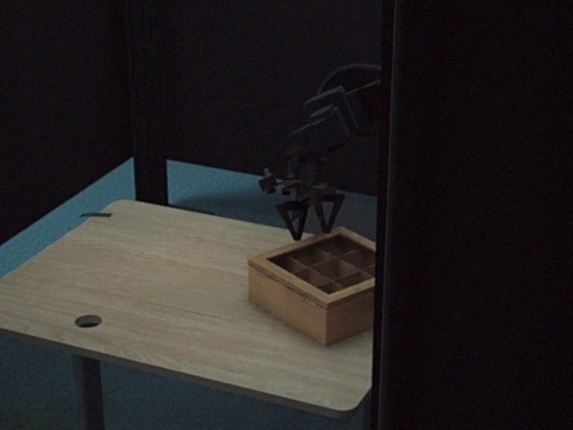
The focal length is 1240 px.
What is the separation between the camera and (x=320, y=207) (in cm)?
230.2

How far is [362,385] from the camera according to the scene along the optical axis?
205.3 centimetres

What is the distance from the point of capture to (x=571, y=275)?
90.0cm

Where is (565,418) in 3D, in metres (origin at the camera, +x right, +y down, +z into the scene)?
(0.212, 0.155, 0.946)

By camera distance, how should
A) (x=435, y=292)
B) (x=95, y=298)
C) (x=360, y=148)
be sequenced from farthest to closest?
(x=360, y=148)
(x=95, y=298)
(x=435, y=292)

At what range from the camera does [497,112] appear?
904mm

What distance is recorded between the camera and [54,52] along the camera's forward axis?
3698mm

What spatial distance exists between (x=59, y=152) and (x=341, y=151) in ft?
2.85

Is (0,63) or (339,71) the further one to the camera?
(0,63)

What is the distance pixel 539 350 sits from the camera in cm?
93.8

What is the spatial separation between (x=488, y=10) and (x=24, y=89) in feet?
9.22

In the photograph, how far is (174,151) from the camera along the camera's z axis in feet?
13.67

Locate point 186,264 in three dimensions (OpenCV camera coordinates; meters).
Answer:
(-0.199, 0.098, 2.469)

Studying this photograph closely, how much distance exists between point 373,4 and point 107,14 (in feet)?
2.83

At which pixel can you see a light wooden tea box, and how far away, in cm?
(339, 304), 215.4 cm

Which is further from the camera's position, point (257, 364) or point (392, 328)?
point (257, 364)

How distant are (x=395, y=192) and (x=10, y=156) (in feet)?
8.87

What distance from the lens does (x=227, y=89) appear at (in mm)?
3993
